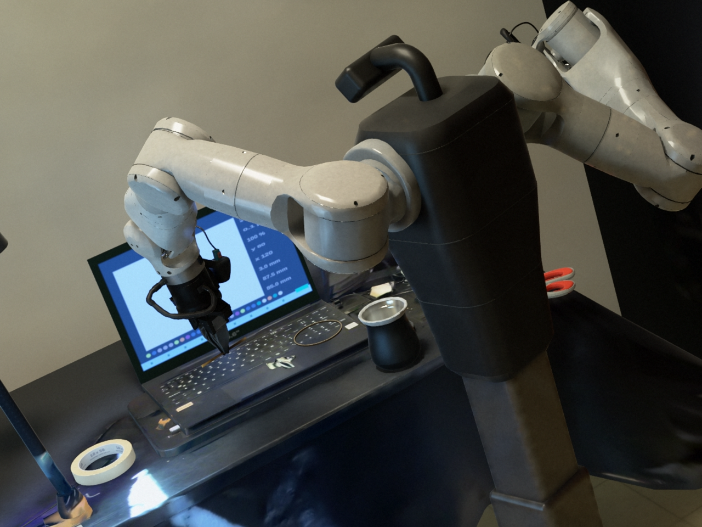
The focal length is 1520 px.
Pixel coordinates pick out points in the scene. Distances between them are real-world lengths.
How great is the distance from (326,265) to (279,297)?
0.747 m

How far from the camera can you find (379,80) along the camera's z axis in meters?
2.109

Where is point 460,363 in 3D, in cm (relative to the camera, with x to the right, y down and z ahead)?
(15.9, 14.5, 220.9)

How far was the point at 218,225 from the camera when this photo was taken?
105.86 inches

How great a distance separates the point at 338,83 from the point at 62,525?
2.641 ft

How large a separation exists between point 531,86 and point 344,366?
0.603 metres

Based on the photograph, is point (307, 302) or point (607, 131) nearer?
point (607, 131)

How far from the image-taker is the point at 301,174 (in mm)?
2009

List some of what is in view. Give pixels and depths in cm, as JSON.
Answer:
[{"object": "white tape roll", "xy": [94, 477], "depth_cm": 242.4}, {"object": "black slab", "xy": [162, 443], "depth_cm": 246.6}, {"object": "black cup", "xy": [393, 348], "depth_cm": 245.5}, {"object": "black lamp", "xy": [74, 500], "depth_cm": 232.2}, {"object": "grey red scissors", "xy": [568, 285], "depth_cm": 255.3}]

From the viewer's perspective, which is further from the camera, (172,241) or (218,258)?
(218,258)

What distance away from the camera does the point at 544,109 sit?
7.278ft

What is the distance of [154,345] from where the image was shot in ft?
8.749

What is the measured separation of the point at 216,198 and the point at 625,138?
0.629m

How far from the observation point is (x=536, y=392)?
2244 millimetres

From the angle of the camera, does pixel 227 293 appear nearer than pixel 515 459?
No

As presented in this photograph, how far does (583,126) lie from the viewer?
2243 millimetres

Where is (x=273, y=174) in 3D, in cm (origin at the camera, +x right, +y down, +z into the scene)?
(-10.3, -11.9, 202.4)

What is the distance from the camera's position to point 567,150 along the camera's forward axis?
2.269 metres
